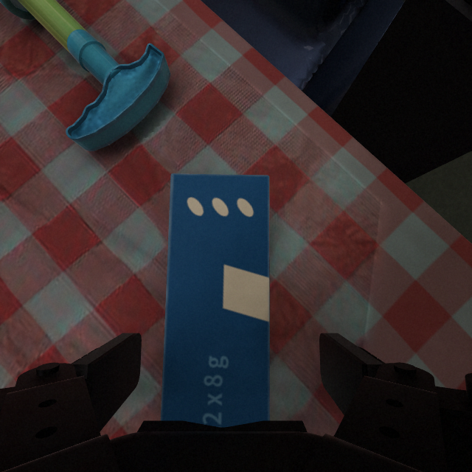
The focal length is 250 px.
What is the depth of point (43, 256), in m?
0.156
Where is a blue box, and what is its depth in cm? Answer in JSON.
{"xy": [230, 249], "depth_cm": 9.7}
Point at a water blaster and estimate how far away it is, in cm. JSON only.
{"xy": [117, 119], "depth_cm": 14.5}
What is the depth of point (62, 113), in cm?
16.8
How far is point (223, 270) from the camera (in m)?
0.096
